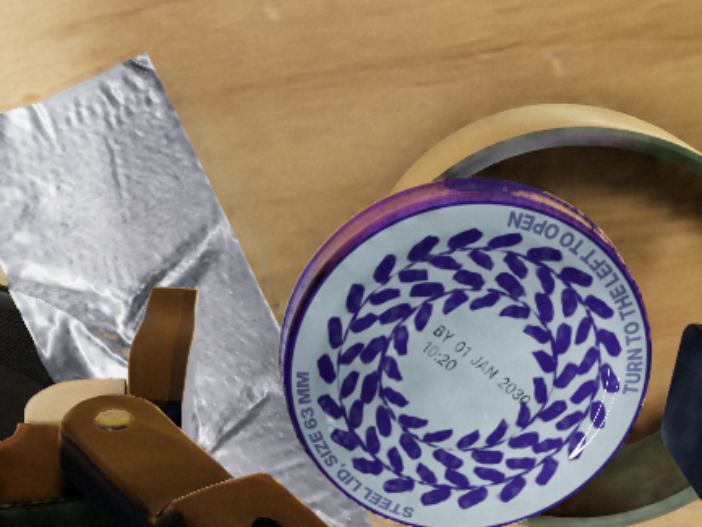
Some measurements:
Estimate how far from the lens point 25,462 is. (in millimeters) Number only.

113

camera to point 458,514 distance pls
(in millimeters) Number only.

190

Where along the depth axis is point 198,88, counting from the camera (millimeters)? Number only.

200

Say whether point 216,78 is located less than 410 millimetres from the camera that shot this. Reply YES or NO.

YES

